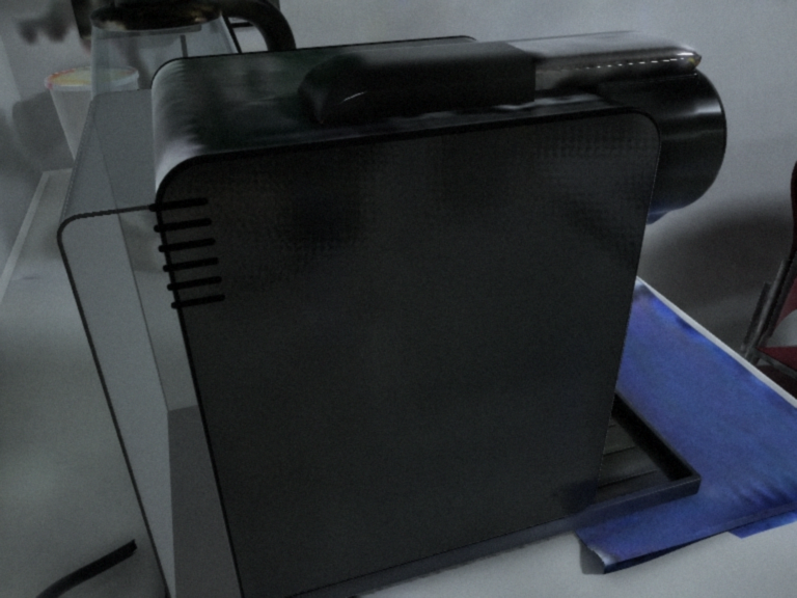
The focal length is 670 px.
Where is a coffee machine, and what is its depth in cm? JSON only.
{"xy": [330, 354], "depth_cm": 26.7}
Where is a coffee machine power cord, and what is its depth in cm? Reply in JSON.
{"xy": [94, 567], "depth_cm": 33.9}
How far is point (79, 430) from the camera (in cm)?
46.7
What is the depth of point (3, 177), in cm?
72.0
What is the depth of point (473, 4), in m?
0.97
